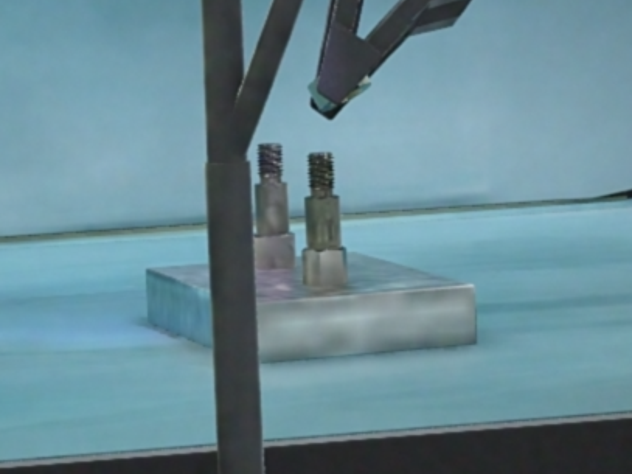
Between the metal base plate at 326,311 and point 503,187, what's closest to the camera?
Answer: the metal base plate at 326,311
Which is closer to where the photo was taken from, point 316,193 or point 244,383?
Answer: point 244,383
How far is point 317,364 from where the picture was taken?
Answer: 1.27m
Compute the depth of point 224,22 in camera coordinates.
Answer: 1.04m
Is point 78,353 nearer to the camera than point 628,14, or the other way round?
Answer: point 78,353
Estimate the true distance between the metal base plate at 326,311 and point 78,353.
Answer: 0.12m
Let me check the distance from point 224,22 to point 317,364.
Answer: 0.26m
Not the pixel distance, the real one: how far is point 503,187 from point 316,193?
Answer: 0.56m
